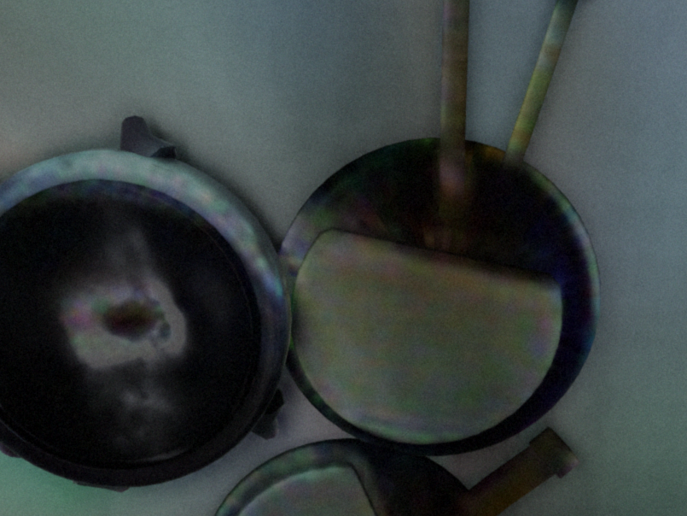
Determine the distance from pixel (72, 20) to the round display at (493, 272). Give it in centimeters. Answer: About 6.2 cm
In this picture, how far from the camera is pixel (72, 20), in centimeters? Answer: About 10.4 cm
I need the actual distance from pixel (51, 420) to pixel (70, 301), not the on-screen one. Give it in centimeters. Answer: About 1.6 cm
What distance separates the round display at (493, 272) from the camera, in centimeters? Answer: About 10.7 cm
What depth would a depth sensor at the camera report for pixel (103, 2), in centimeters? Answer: About 10.4 cm
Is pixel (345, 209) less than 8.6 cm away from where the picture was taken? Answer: No
